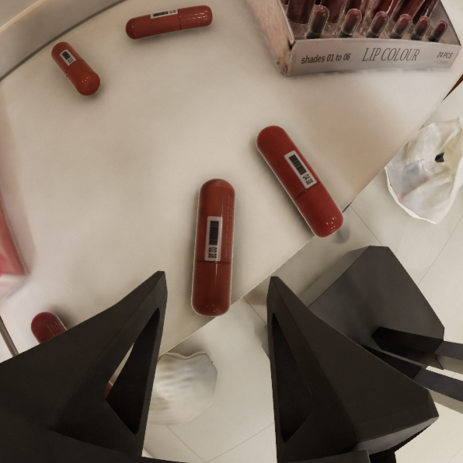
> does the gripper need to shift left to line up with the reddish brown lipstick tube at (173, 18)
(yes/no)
Yes.
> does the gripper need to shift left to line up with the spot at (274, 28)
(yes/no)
No.
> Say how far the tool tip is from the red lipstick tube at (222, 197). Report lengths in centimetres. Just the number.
5.9
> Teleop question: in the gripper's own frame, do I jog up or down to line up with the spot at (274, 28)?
up
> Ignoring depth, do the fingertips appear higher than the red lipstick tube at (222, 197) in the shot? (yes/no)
No.
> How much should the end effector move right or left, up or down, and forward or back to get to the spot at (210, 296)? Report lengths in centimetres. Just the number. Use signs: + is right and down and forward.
-0.5, 2.7, 2.0
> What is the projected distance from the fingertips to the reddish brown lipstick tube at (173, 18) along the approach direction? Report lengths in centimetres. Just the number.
16.9
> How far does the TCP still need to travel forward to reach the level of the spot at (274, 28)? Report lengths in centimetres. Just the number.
15.7
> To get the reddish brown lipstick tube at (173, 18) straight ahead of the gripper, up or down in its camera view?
up
